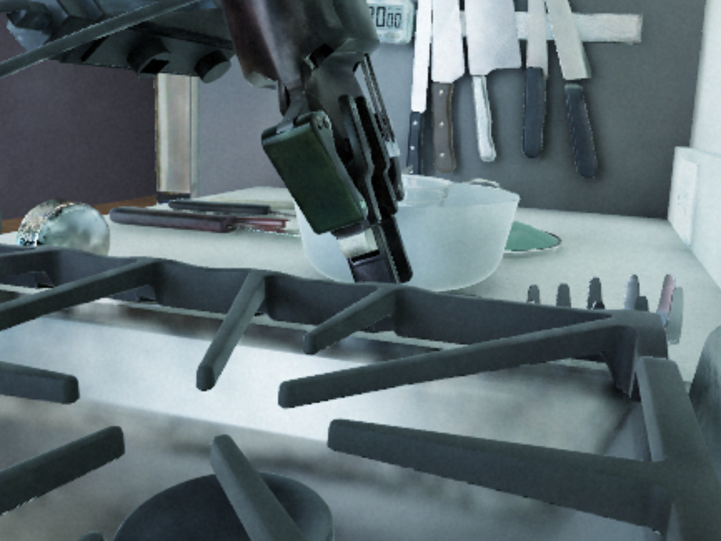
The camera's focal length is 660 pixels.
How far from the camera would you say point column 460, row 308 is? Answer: Approximately 12.0 in
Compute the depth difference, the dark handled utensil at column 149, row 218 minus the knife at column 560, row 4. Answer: Approximately -6.7 in
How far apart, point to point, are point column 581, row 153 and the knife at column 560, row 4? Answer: Approximately 8.1 in
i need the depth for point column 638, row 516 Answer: Approximately 5.9 in
